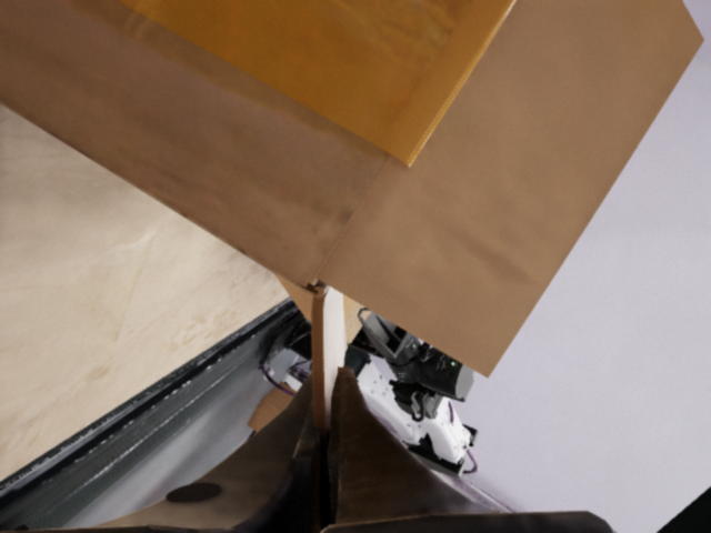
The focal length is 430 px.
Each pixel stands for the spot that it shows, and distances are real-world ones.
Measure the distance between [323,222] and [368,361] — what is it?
0.74 metres

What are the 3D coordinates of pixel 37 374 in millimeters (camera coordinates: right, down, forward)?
(-216, 74, 291)

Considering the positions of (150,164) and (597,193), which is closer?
(150,164)

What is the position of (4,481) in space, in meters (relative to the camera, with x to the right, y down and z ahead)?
(-0.288, 0.177, 0.352)

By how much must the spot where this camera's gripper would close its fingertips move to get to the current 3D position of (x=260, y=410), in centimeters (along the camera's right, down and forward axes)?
(-22.5, 32.3, 91.5)

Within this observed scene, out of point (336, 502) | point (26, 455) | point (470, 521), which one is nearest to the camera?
point (470, 521)

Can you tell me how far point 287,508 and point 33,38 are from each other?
10.1 centimetres

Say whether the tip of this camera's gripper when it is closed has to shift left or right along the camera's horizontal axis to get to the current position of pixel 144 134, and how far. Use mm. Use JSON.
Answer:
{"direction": "left", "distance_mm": 34}

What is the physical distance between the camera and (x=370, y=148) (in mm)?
86

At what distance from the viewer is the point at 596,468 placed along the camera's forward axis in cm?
102.0

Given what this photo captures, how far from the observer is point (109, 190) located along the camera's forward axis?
0.26 meters

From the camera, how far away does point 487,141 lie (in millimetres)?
93

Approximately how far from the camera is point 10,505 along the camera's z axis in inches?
13.62

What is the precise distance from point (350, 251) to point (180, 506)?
5.2 cm

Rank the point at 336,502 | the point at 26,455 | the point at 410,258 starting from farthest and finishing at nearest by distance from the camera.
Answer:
the point at 26,455
the point at 410,258
the point at 336,502

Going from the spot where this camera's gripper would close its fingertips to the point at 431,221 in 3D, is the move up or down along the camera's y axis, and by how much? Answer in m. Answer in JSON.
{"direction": "up", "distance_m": 0.040}

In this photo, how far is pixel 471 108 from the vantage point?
9.0cm

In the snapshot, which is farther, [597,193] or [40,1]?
[597,193]

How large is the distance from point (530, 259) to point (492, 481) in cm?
119.3

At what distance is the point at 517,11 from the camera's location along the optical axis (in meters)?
0.09

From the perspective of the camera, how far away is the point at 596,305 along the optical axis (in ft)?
3.08

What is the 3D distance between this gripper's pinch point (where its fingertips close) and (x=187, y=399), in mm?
513

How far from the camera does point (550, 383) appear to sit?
1.01 m

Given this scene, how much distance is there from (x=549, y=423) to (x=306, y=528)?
3.683 ft

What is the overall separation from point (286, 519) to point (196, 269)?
1.208 ft

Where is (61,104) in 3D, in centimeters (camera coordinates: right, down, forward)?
(-5.9, -3.2, 8.5)

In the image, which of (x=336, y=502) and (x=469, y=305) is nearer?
(x=336, y=502)
